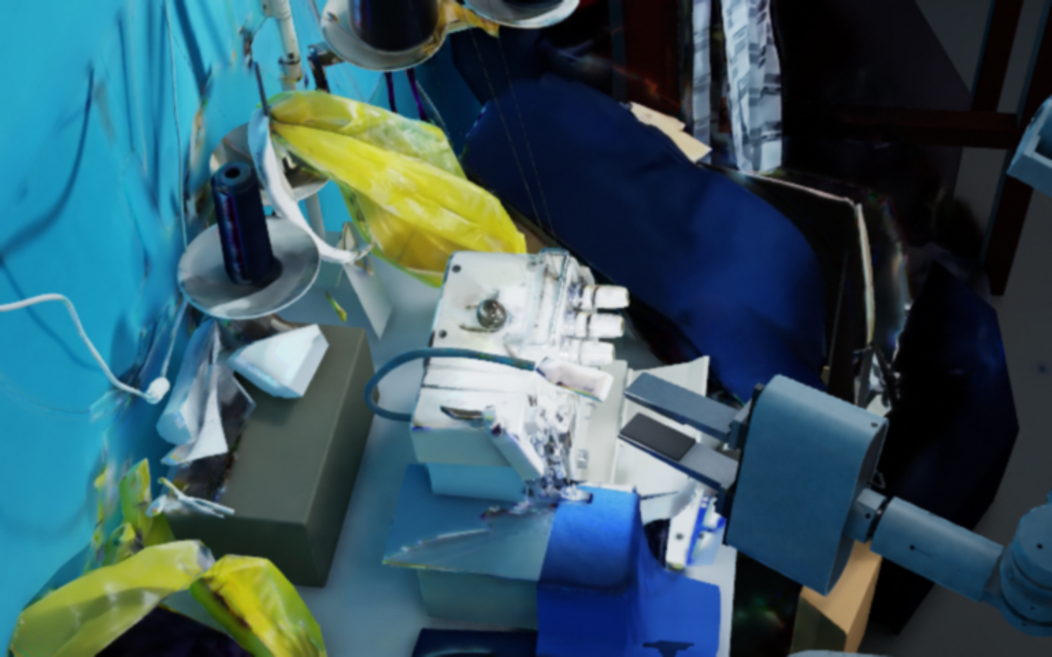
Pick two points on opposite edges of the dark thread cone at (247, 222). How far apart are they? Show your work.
Actual size ≈ 3.9 cm
Edges: (218, 227), (265, 219)
Size in the image = √((265 - 218)² + (227 - 219)²) = 48 px
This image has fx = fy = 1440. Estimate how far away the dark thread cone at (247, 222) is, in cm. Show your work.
Depth = focal length × actual size / size in the image = 1440 × 3.9 / 48 = 117.0 cm
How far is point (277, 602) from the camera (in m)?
1.130
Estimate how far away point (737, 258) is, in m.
1.349
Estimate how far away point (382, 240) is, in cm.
131.3
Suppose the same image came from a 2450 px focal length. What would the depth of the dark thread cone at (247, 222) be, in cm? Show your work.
Depth = focal length × actual size / size in the image = 2450 × 3.9 / 48 = 199.1 cm
